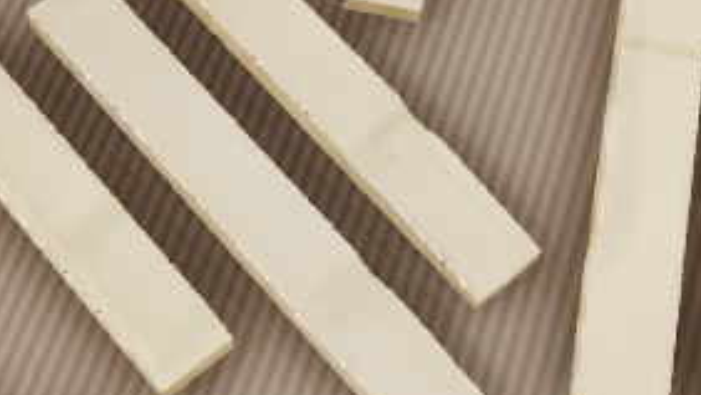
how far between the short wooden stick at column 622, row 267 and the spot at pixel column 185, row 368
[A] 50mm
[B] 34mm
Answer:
[A] 50mm
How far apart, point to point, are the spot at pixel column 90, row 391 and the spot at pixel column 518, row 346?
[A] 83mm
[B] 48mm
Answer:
[B] 48mm
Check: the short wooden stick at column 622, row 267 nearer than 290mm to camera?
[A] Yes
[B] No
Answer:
[A] Yes
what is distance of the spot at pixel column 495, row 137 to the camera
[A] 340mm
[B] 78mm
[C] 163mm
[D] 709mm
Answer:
[C] 163mm
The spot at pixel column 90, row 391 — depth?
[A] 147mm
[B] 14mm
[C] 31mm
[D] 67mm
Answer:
[A] 147mm
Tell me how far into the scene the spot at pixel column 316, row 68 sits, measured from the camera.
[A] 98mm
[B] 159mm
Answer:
[B] 159mm
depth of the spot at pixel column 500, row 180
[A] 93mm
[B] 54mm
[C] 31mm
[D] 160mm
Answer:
[D] 160mm
